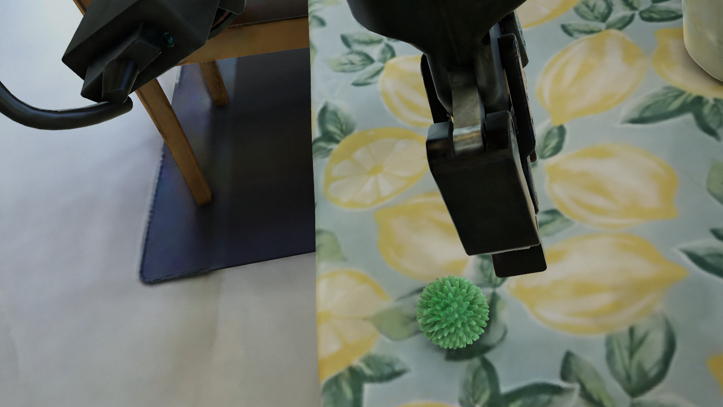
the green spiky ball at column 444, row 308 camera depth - 443 mm.
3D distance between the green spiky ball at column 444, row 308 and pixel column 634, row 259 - 112 mm.
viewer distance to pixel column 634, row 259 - 468 mm.
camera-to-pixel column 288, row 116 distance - 1808 mm.
